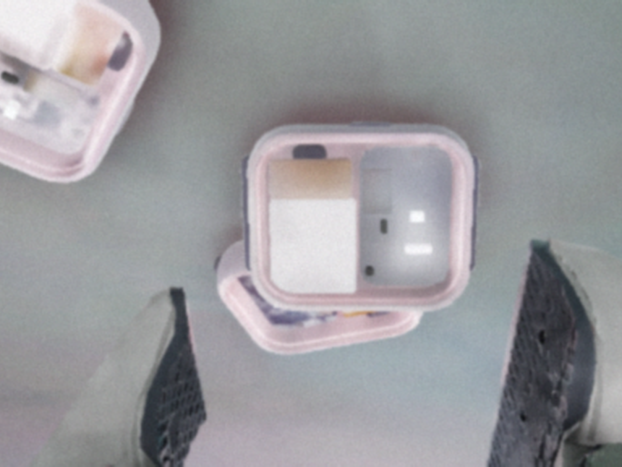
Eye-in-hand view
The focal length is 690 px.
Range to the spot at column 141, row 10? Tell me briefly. 115 mm.
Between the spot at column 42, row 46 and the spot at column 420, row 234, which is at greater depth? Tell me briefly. The spot at column 420, row 234 is the more distant one.
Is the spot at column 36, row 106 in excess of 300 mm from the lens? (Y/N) N
